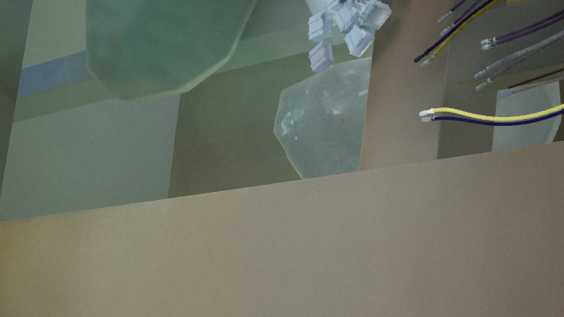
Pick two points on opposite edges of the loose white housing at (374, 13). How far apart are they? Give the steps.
Physical size ≈ 1.1 cm
Edge pixels: (365, 25), (382, 3)
Size in pixels = √((382 − 365)² + (25 − 3)²) = 28 px
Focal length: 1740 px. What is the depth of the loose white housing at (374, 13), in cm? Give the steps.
Distance from the camera = focal length × physical size ÷ size in pixels = 1740 × 1.1 ÷ 28 = 68.4 cm
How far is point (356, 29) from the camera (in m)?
0.673
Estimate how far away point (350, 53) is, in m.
0.674
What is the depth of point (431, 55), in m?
0.640
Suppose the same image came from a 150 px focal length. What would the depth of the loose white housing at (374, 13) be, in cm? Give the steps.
Distance from the camera = focal length × physical size ÷ size in pixels = 150 × 1.1 ÷ 28 = 5.9 cm
